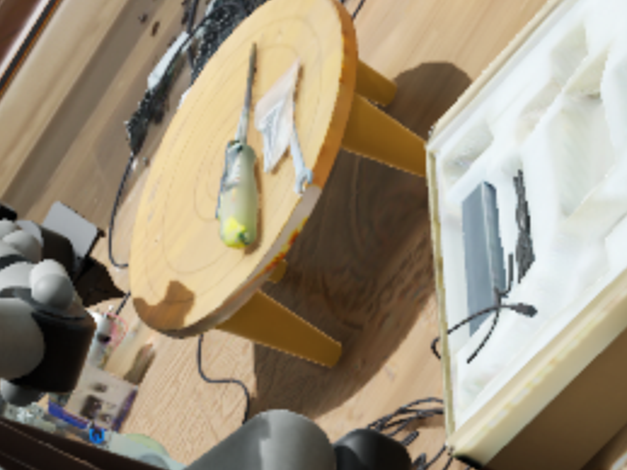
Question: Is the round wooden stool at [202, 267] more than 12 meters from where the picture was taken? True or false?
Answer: false

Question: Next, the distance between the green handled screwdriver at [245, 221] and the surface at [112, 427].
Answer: 0.52 meters

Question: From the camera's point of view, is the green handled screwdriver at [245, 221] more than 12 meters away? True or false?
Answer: false

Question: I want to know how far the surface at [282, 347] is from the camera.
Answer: 4.86 meters

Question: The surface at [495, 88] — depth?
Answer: 4.63 meters

